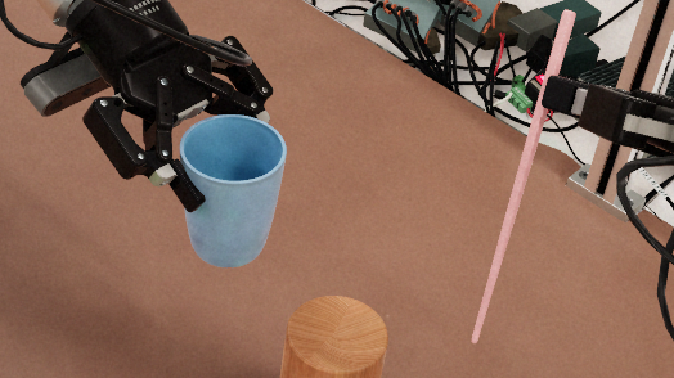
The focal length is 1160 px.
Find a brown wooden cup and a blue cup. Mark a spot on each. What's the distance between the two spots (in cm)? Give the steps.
Brown wooden cup: at (332, 361), depth ~ 89.6 cm
Blue cup: at (250, 162), depth ~ 92.3 cm
Offset across the image ~ 16.6 cm
Depth offset = 92.3 - 89.6 = 2.7 cm
Total distance = sqrt(offset across the image**2 + depth offset**2) = sqrt(16.6**2 + 2.7**2) = 16.8 cm
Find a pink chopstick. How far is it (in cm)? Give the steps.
Location: (556, 67)
Edge pixels: (475, 343), (570, 10)
Span in the image = sqrt((570 - 475)**2 + (343 - 10)**2) = 346 px
Actual span ~ 22.7 cm
Distance from the camera = focal length * actual span / span in the image = 1160 * 22.7 / 346 = 76.1 cm
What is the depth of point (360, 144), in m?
1.314
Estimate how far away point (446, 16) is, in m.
1.491
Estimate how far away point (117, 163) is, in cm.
84.8
